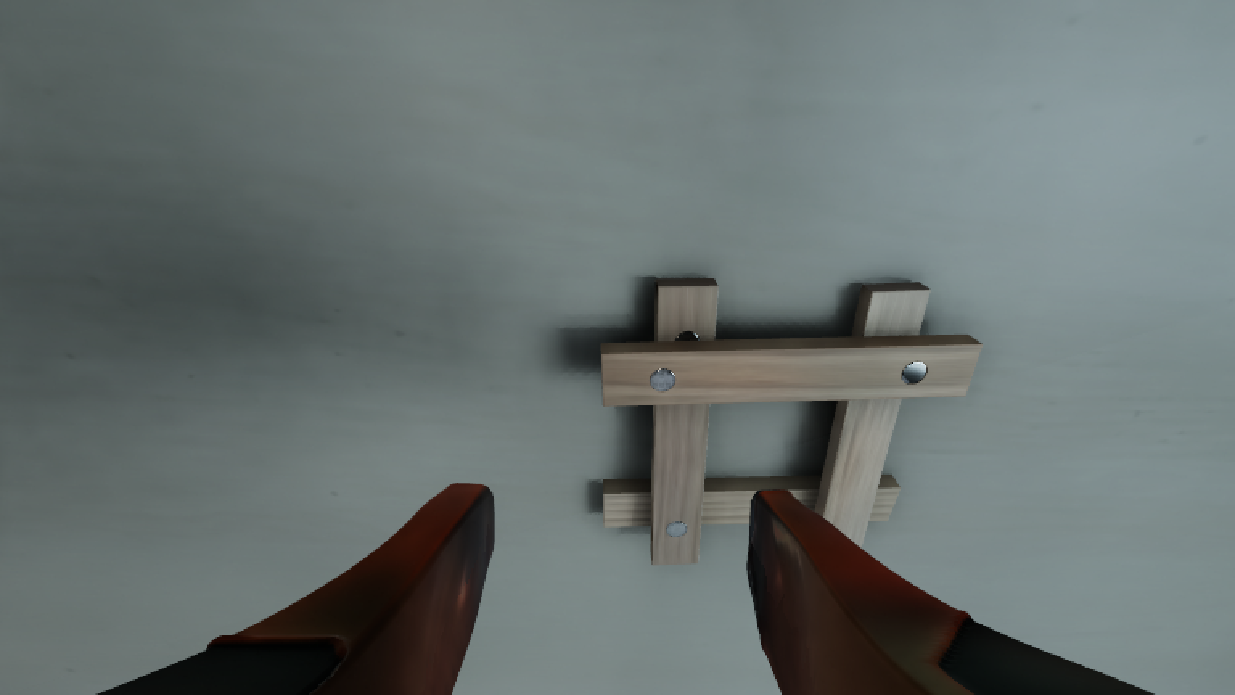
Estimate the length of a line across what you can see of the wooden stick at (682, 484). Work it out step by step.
Real size ~ 1.8 cm
Edge pixels: (651, 484), (703, 485)
Size in the image = sqrt((703 - 651)**2 + (485 - 484)**2) = 52 px
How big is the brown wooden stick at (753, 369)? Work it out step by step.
Real size ~ 10.9 cm
Edge pixels: (601, 374), (975, 364)
Size in the image = sqrt((975 - 601)**2 + (374 - 364)**2) = 374 px
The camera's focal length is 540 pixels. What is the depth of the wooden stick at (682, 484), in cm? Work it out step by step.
Depth = focal length * real size / size in the image = 540 * 1.8 / 52 = 18.7 cm
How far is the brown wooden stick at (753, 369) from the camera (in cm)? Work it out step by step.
Depth = focal length * real size / size in the image = 540 * 10.9 / 374 = 15.7 cm
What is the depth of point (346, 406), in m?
0.178
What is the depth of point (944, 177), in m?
0.145
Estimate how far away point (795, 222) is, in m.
0.150
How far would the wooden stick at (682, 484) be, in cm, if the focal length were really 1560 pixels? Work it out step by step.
Depth = focal length * real size / size in the image = 1560 * 1.8 / 52 = 54.0 cm
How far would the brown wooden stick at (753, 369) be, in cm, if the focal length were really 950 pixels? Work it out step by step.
Depth = focal length * real size / size in the image = 950 * 10.9 / 374 = 27.7 cm
